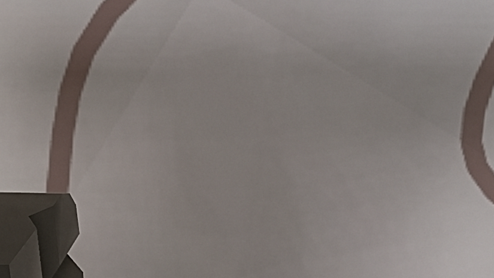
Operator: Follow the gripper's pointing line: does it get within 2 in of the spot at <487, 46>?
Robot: no
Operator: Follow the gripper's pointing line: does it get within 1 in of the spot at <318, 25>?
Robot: no
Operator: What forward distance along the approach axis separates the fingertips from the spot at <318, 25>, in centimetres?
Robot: Roughly 30 cm ahead of the tips.
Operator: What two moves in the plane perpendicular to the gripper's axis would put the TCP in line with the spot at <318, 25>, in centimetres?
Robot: To line the gripper up with the spot at <318, 25> in its own frame, it should move 2 cm to the left and 6 cm down.
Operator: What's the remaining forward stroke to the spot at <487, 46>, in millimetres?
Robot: 302 mm in the pointing direction.
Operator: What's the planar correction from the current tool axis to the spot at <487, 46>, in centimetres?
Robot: Shift 5 cm to the right and 7 cm down.
